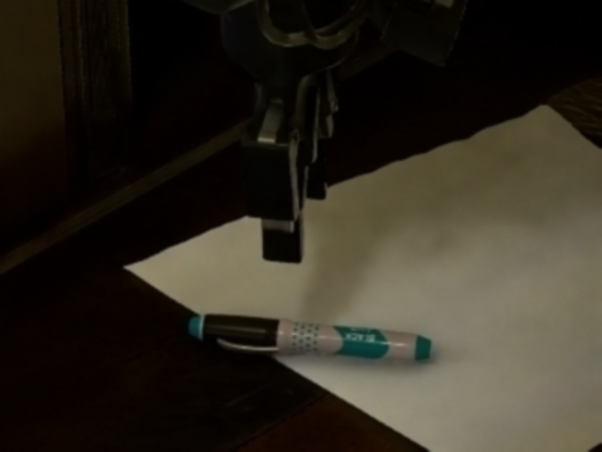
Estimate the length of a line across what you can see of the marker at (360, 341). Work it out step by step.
Physical size ≈ 8.7 cm
Endpoints: (278, 335), (432, 347)
Size in the image = sqrt((432 - 278)^2 + (347 - 335)^2) = 154 px
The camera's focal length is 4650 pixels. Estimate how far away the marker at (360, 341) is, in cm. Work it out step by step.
Depth = focal length * physical size / size in the image = 4650 * 8.7 / 154 = 262.7 cm
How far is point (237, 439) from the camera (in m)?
2.583
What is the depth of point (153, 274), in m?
2.716
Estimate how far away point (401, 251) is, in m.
2.721
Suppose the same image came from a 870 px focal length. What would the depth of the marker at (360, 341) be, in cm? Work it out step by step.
Depth = focal length * physical size / size in the image = 870 * 8.7 / 154 = 49.1 cm
